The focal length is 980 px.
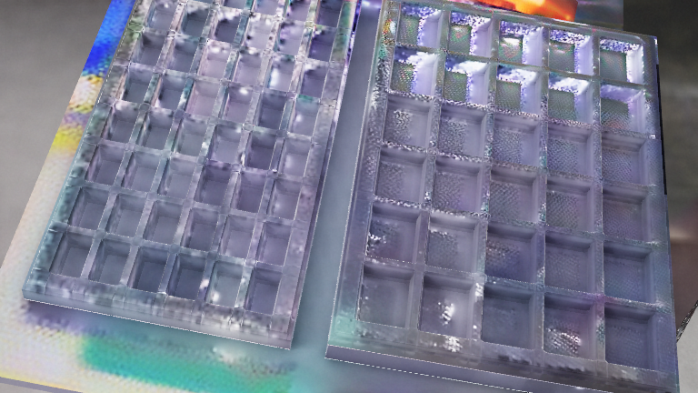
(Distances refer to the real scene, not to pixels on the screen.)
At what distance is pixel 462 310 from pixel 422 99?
26.8 centimetres

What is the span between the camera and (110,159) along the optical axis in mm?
1107

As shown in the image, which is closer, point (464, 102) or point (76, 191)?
point (76, 191)

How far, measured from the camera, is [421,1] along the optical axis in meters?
1.237

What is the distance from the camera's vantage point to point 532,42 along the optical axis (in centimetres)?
124.8

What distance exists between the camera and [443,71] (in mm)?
1177

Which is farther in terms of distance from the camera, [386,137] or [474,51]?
[474,51]

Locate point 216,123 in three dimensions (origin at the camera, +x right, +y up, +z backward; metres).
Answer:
(-0.153, 0.085, -1.126)

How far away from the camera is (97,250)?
3.341ft

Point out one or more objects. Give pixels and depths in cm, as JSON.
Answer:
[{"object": "compartment tray", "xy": [514, 274], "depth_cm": 105.3}]

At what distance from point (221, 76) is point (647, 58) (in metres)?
0.533

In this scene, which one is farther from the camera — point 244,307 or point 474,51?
point 474,51

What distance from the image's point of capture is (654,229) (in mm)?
1080

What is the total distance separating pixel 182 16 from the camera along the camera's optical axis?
1218 millimetres

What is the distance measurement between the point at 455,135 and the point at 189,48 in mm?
344

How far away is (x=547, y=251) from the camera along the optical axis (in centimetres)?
107.4

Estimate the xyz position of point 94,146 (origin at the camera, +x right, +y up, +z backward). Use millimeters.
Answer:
(-284, 55, -1090)

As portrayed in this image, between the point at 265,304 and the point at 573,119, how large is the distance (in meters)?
0.444
